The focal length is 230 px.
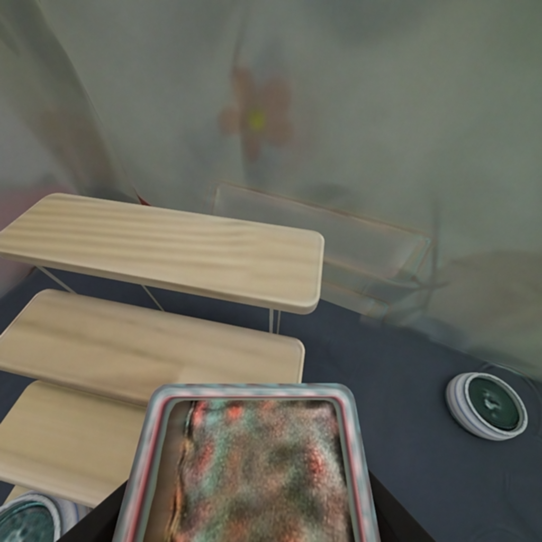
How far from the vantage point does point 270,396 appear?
0.06 m

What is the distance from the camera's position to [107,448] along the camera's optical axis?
0.514 ft

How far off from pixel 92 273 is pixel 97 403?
0.10 meters

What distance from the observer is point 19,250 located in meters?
0.14

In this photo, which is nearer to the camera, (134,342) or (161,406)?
(161,406)

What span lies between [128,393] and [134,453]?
54 millimetres

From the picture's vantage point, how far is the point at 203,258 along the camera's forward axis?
0.14 metres

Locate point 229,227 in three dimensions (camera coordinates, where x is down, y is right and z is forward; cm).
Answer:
(-2.8, -2.7, 15.1)

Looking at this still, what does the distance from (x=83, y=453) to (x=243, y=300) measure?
0.15 metres

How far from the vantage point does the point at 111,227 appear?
149 millimetres

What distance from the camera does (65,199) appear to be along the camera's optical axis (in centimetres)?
16.5

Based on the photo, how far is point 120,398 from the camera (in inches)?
5.33

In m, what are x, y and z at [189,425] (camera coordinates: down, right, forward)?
(0.041, -0.022, 0.063)

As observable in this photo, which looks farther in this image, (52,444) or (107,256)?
(52,444)

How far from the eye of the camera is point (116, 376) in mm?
142

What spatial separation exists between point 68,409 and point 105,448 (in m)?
0.04

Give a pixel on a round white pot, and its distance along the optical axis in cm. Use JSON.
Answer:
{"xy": [466, 403], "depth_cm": 24.5}

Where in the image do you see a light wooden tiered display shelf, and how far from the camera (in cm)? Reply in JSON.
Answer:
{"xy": [119, 346], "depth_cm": 15.2}
